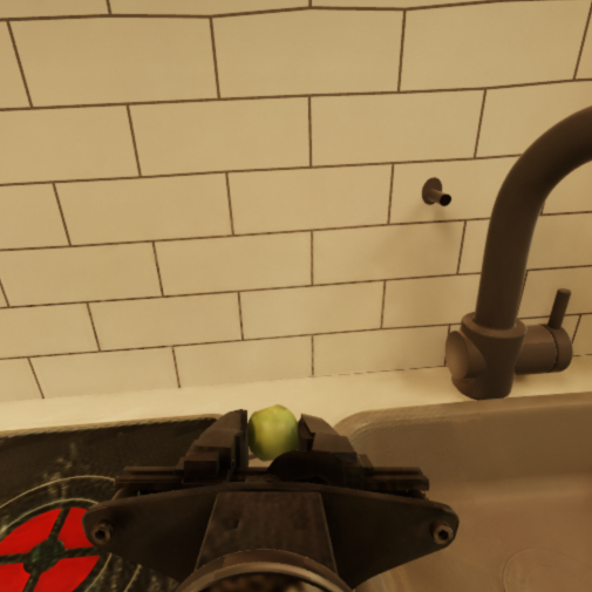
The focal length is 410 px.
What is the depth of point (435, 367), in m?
0.31
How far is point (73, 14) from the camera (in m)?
0.20
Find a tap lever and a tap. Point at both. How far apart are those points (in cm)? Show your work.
Tap lever: pixel (559, 306), depth ~ 25.6 cm
Tap: pixel (492, 362), depth ~ 25.3 cm
Difference in the image plane ~ 5.6 cm
Depth difference = 25.6 - 25.3 = 0.3 cm
Straight-line distance = sqrt(difference in the image plane**2 + depth difference**2) = sqrt(5.6**2 + 0.3**2) = 5.6 cm
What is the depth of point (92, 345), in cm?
27.9
